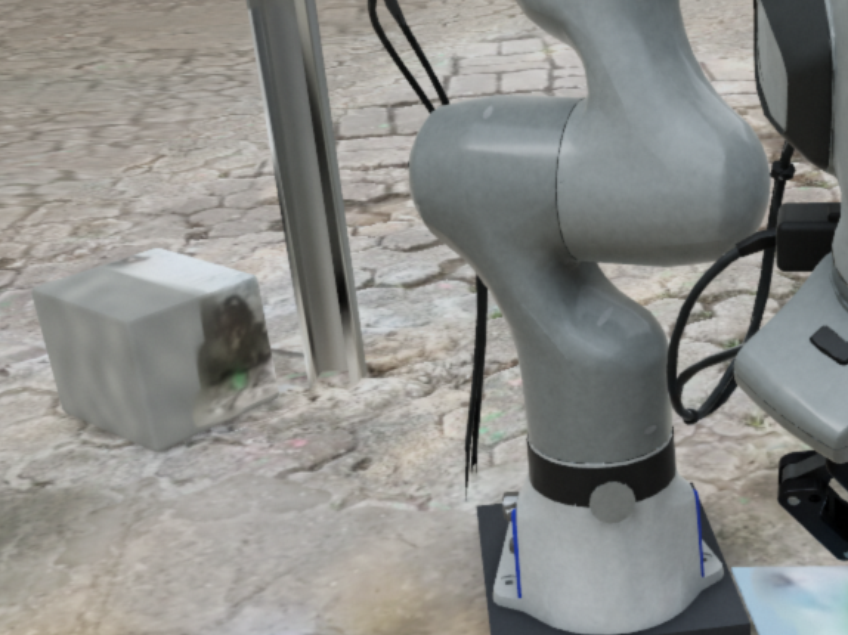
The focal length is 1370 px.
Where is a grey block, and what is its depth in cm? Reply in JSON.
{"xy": [158, 372], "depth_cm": 139.5}
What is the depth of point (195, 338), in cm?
141.7
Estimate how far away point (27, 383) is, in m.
1.606
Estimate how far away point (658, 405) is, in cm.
99.8
